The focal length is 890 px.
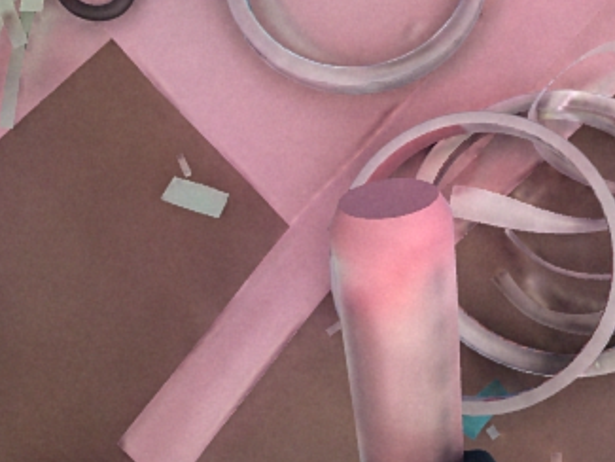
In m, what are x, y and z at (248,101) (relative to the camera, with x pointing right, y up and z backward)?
(-0.019, 0.043, -0.298)

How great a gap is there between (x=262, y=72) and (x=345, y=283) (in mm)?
213

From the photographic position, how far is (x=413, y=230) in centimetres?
9.0

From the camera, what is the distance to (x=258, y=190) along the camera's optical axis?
0.29 m

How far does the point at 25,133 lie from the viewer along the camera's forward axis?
1.020ft

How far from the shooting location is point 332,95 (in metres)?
0.29

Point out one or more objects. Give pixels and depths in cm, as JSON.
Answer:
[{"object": "white tape roll", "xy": [460, 122], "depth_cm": 25.6}]

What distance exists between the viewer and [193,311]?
289 mm

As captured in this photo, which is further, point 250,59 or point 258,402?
point 250,59

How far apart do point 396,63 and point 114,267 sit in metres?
0.11

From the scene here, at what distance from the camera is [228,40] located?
0.996ft

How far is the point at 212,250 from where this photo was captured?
292 millimetres

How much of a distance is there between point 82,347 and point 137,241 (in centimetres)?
3.7

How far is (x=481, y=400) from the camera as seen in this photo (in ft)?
0.81

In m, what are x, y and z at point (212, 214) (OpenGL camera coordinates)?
(-0.030, 0.005, -0.292)

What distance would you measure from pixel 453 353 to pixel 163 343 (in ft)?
0.66
